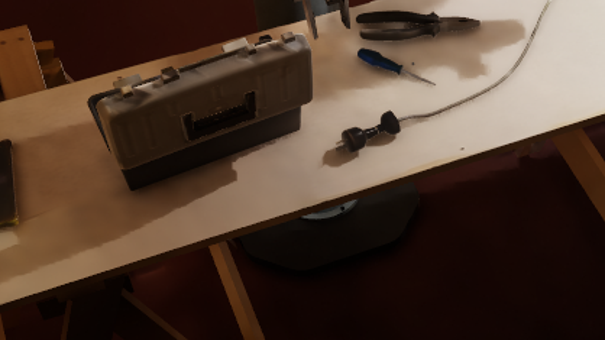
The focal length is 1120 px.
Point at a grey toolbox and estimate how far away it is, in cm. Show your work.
Position in the image: (181, 133)
Edge pixels: (105, 142), (312, 67)
Size in pixels = sqrt((312 - 105)**2 + (142 - 67)**2) = 220 px
Physical size ~ 31.4 cm
Depth = focal length * physical size / size in pixels = 1120 * 31.4 / 220 = 159.9 cm
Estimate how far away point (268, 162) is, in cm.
177.3
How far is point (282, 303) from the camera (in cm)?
254.9
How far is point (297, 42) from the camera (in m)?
1.608
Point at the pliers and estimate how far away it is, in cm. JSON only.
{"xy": [432, 22], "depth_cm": 196.6}
